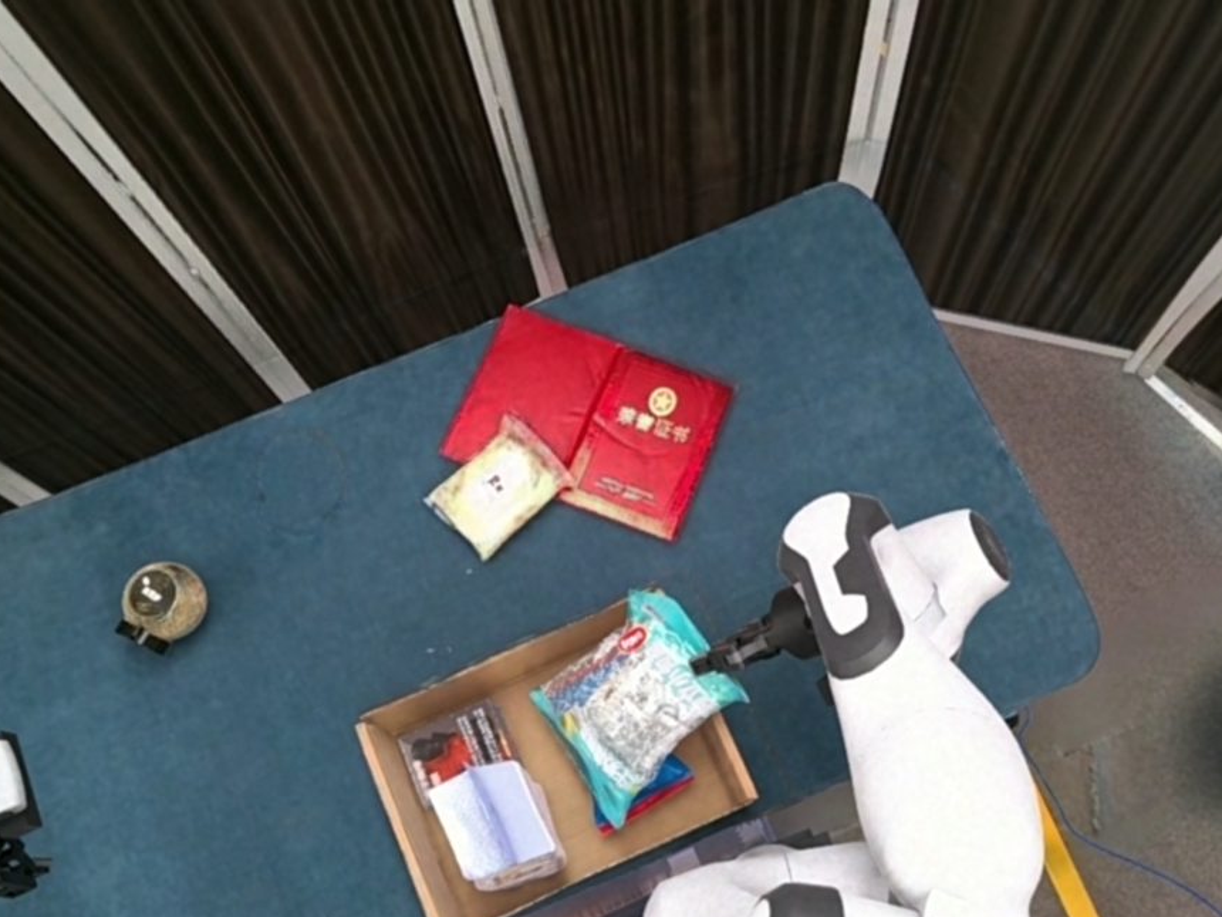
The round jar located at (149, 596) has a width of 9 centimeters.
